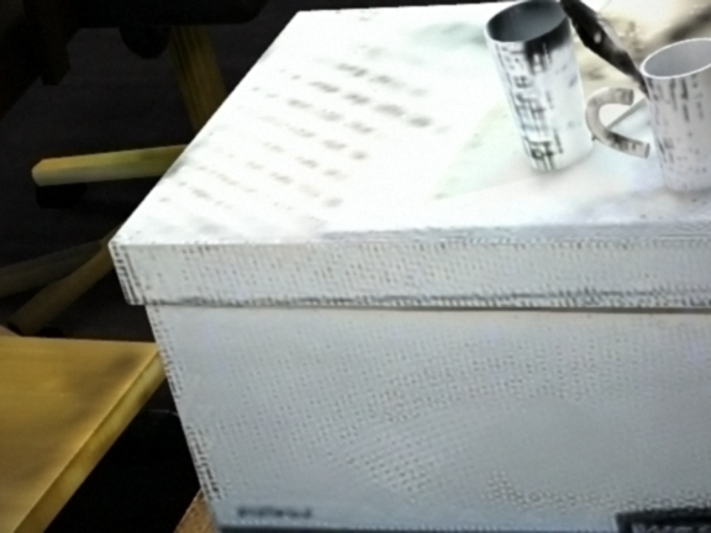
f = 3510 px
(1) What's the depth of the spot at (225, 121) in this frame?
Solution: That's 2.53 m.
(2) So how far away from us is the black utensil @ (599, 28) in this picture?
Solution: It's roughly 2.22 m from the lens.
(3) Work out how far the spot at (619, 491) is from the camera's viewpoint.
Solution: About 2.36 m from the camera.
